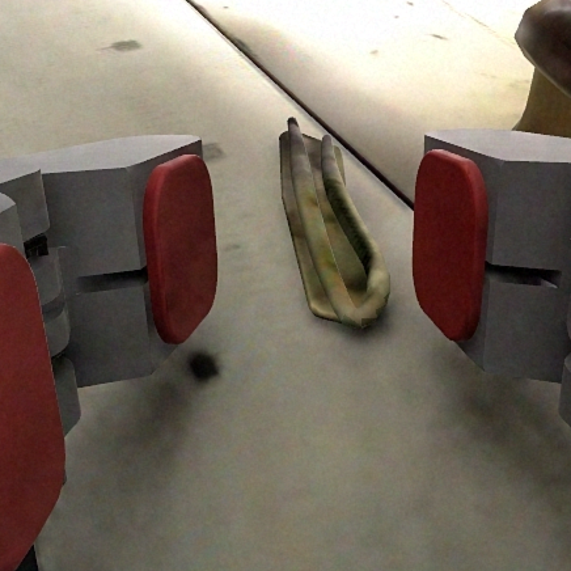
distance from point (334, 318) to the folded olive strip at (346, 291) = 0.3 inches.
nearest to cam (point (221, 117)|point (212, 521)) = Point (212, 521).
point (294, 529) distance from lens = 4.6 inches.
farther target (the folded olive strip at (346, 291), point (164, 151)) = The folded olive strip at (346, 291).
measured distance point (212, 521) to point (164, 151) = 2.6 inches.
closer to viewer point (71, 333) vs point (334, 318) = Point (71, 333).
